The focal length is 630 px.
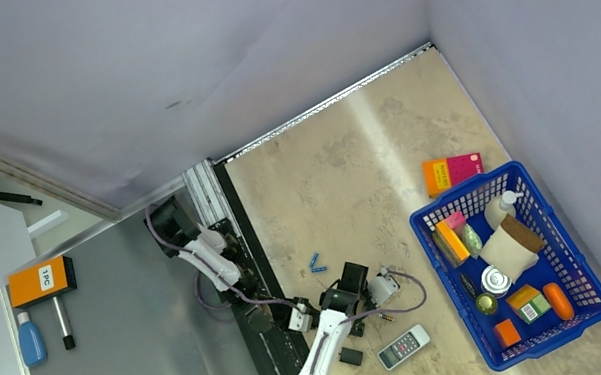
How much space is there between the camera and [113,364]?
69.49 inches

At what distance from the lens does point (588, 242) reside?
138.5 cm

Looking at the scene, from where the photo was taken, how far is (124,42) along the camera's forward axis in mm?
1287

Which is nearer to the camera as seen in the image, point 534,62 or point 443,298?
point 534,62

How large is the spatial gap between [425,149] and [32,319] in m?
1.246

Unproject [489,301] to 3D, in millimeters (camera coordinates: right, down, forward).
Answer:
(418, 252, 1378)

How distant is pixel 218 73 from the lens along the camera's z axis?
4.999 ft

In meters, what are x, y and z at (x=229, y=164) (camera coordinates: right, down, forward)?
(-0.208, -0.067, 1.853)

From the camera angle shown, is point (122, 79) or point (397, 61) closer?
point (122, 79)

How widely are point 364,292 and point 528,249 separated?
0.386 metres

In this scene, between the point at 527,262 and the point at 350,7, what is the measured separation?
2.418ft

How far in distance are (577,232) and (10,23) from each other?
1256 millimetres

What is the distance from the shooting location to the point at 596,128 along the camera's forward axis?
1007 mm

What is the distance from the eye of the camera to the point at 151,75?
1.420 meters

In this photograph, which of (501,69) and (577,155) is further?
(501,69)

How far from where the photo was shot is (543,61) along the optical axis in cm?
107.3

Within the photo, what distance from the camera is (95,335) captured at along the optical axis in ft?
5.916
